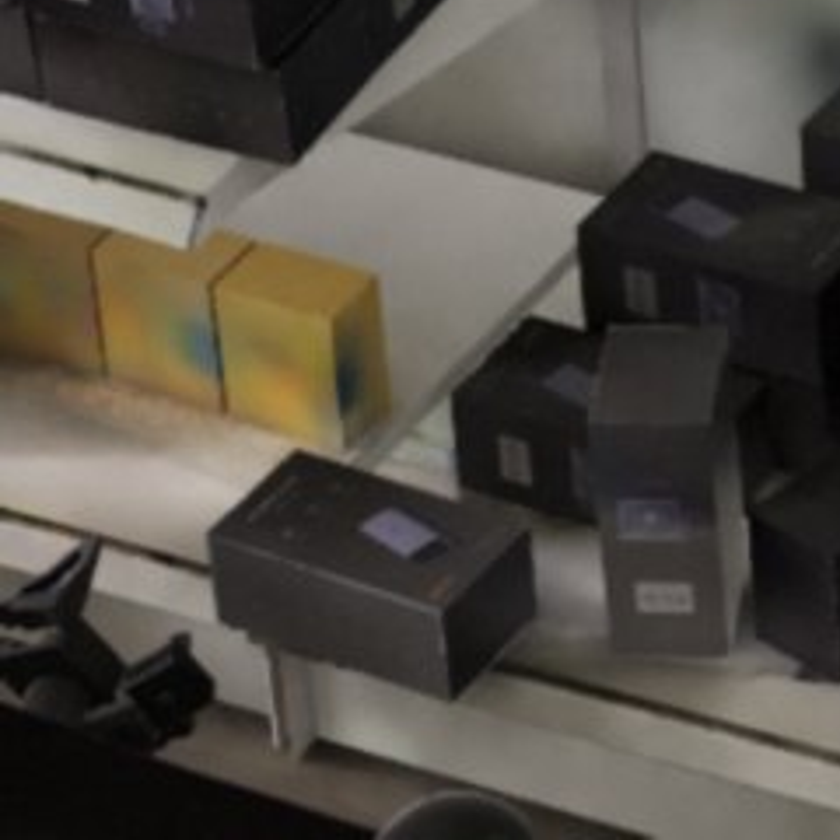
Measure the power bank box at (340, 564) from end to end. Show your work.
Real span ≈ 20.5 cm
Edges: (217, 523), (526, 626)
Span in pixels = √((526 - 217)² + (626 - 523)²) = 326 px
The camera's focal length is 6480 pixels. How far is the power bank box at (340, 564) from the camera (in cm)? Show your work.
Depth = focal length × real span / span in pixels = 6480 × 20.5 / 326 = 407.5 cm
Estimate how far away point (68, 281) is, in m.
4.298
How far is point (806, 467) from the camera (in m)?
4.199
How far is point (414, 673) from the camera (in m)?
4.026
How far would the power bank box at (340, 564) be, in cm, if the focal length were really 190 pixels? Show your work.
Depth = focal length × real span / span in pixels = 190 × 20.5 / 326 = 11.9 cm
